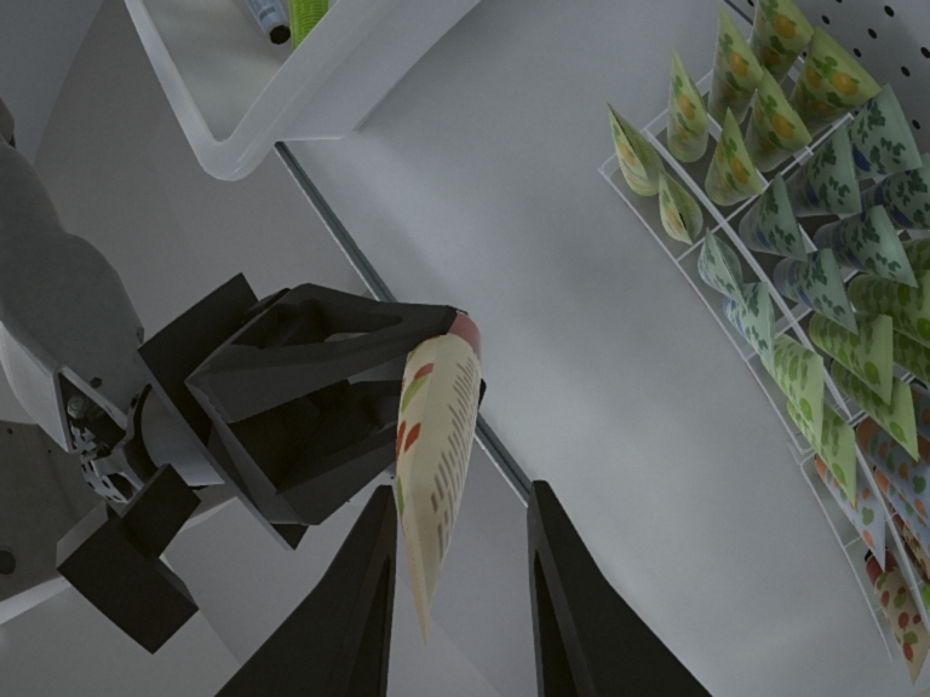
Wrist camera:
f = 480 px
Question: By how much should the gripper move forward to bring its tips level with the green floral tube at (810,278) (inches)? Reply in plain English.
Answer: 3.5 inches more.

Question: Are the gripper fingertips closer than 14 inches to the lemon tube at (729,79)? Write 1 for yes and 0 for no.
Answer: 1

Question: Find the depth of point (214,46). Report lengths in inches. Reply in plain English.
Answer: I'd say 12.2 inches.

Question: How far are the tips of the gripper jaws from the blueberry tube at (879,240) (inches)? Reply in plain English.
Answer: approx 7.5 inches

